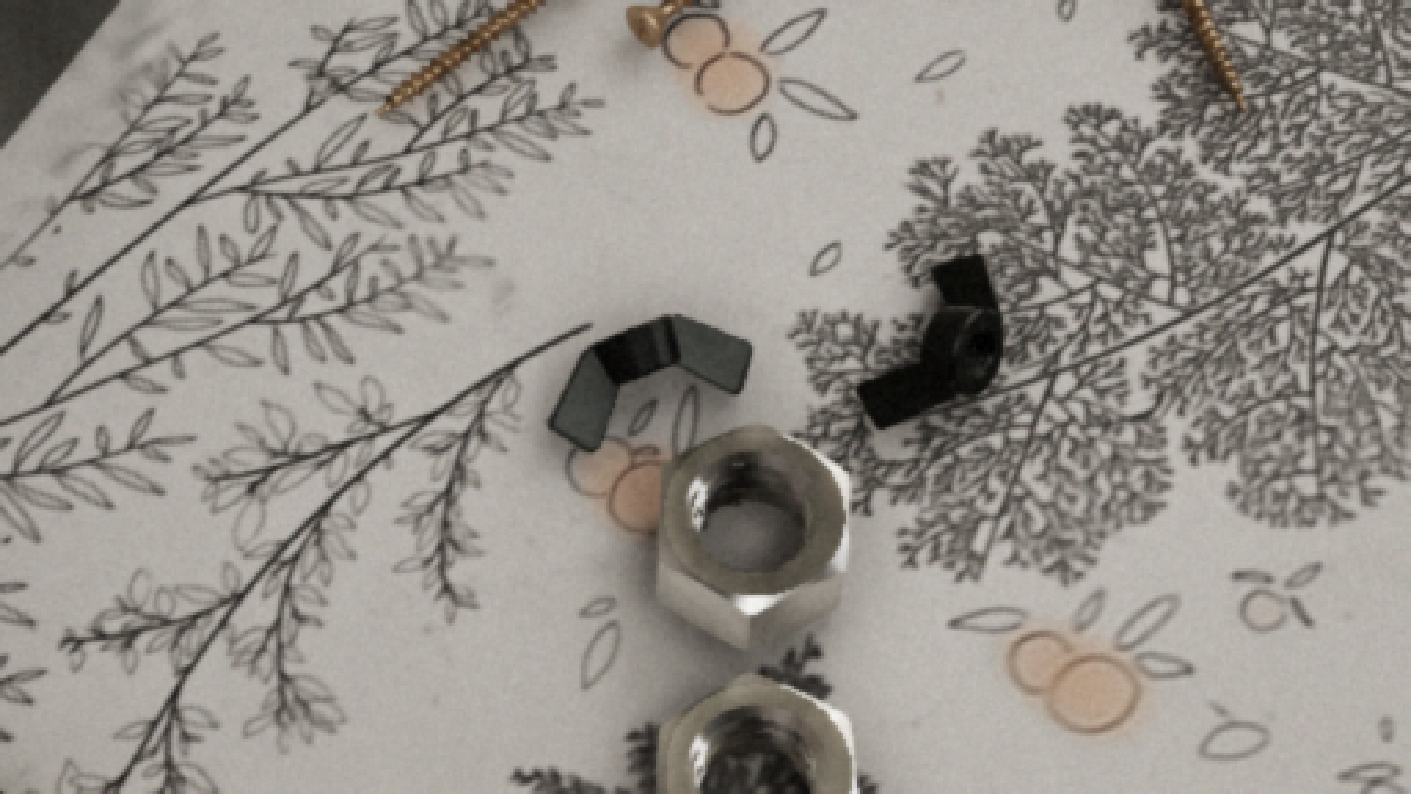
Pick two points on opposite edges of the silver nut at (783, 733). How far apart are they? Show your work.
Physical span ≈ 2.3 cm
Edges: (659, 733), (851, 733)
Apparent span = 851 − 659 = 192 px
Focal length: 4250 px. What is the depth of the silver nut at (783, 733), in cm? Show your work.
Depth = focal length × physical span ÷ apparent span = 4250 × 2.3 ÷ 192 = 50.9 cm
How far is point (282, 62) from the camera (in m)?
0.555
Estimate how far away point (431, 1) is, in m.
0.560
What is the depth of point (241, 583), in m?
0.521
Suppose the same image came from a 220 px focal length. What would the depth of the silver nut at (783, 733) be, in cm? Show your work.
Depth = focal length × physical span ÷ apparent span = 220 × 2.3 ÷ 192 = 2.6 cm
